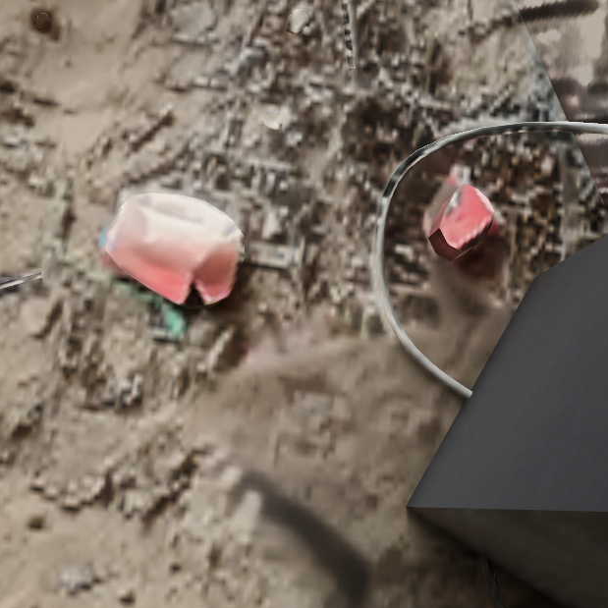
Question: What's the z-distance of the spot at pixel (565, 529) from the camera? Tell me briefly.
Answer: The camera is 11.8 inches from the spot at pixel (565, 529).

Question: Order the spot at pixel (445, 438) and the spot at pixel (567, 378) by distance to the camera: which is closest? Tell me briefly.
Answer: the spot at pixel (567, 378)

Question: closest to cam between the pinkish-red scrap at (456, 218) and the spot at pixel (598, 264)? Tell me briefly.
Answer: That's the spot at pixel (598, 264).

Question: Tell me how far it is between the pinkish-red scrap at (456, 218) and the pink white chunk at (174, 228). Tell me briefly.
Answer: They're about 5.7 inches apart.

